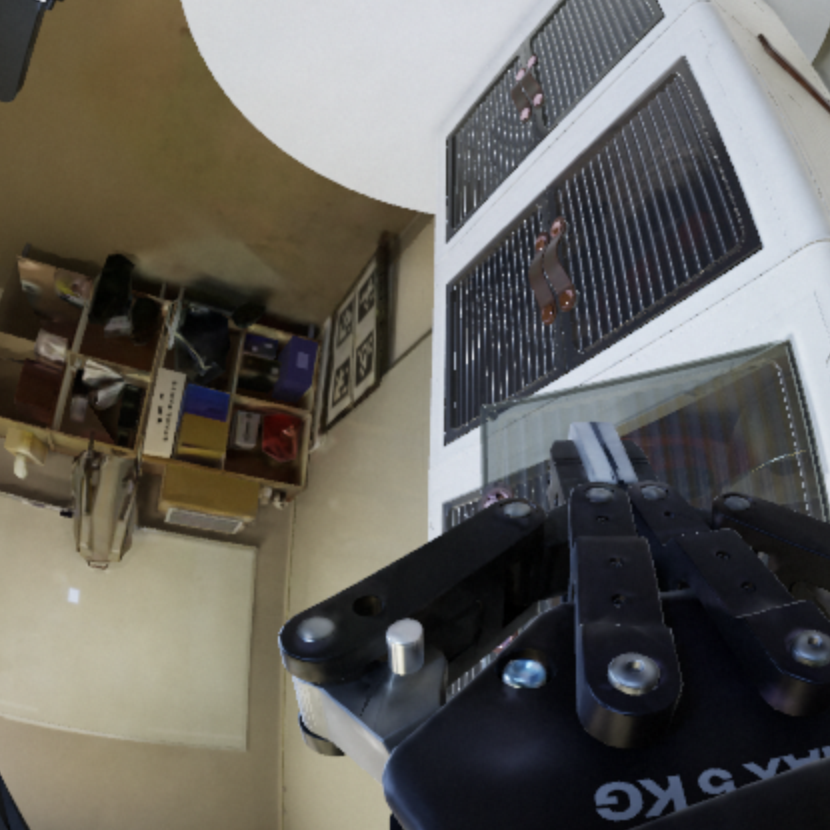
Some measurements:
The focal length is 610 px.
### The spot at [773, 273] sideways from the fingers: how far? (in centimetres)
From here, 14.8 cm to the right.

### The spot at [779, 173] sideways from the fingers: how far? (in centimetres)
From here, 16.3 cm to the right.

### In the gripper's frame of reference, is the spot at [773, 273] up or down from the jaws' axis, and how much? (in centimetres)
Shift 2.9 cm up.

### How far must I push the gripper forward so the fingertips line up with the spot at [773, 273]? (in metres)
0.168 m more.

